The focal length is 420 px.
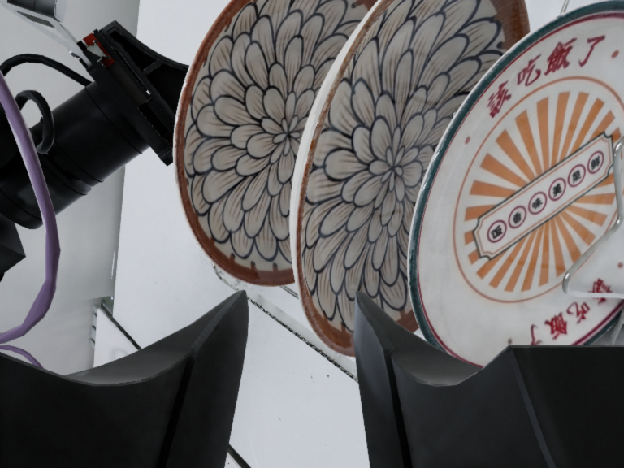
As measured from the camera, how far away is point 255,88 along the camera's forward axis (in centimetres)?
26.3

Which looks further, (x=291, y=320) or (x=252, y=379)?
(x=252, y=379)

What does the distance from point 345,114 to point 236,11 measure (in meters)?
0.078

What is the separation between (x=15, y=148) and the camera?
0.263 m

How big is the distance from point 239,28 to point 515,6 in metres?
0.145

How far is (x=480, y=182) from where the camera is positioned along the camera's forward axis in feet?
0.610

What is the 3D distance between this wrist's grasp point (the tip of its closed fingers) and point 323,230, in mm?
74

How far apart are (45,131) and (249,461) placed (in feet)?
1.516

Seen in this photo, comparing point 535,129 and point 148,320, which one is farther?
point 148,320

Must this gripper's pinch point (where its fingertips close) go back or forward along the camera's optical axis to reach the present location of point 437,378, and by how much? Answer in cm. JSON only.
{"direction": "back", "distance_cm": 7.5}

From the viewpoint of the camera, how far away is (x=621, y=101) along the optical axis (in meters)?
0.200

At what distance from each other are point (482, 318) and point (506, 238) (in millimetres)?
43

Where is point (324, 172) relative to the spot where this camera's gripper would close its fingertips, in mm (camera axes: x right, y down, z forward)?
(12, -45, 56)

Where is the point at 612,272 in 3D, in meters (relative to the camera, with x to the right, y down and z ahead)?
(0.171, 0.022, 0.240)

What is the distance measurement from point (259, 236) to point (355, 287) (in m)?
0.089

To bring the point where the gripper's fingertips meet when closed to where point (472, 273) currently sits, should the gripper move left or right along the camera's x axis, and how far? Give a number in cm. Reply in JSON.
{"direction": "right", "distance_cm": 8.4}

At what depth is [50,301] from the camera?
0.765 feet

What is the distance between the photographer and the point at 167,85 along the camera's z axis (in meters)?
0.308

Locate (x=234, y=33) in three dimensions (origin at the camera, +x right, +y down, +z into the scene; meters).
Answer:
(-0.042, -0.108, 0.227)

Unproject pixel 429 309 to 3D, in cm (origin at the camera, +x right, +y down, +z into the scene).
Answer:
(5.2, 3.4, 18.8)

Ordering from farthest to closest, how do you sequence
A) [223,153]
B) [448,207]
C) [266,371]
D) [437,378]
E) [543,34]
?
1. [266,371]
2. [223,153]
3. [448,207]
4. [543,34]
5. [437,378]

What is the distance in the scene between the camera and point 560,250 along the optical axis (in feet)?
0.729

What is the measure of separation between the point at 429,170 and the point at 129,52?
242 mm

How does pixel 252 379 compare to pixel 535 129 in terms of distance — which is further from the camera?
pixel 252 379

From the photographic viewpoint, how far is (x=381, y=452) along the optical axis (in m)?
0.097

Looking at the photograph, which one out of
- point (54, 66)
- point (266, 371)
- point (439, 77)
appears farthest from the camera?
point (266, 371)

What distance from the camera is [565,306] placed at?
0.778 feet
